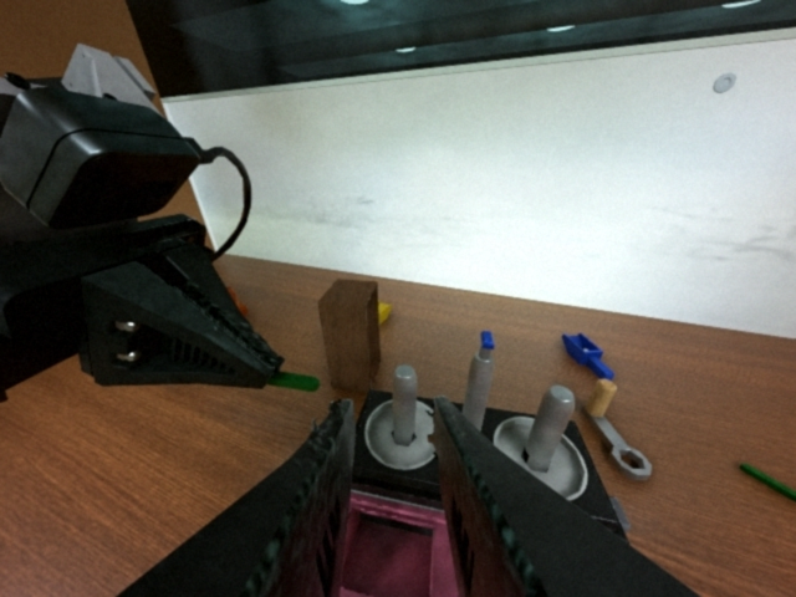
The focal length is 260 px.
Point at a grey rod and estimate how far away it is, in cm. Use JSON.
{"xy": [402, 411], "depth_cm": 12.8}
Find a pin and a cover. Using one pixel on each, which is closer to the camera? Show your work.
Pin: pixel (295, 381), depth ≈ 14.1 cm
Cover: pixel (350, 365), depth ≈ 30.6 cm
Depths: 14.1 < 30.6
Closer to the camera: pin
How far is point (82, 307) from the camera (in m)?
0.11
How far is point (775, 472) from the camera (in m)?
0.24
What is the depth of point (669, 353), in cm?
38.8
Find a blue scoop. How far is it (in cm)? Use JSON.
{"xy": [570, 343], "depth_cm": 38.2}
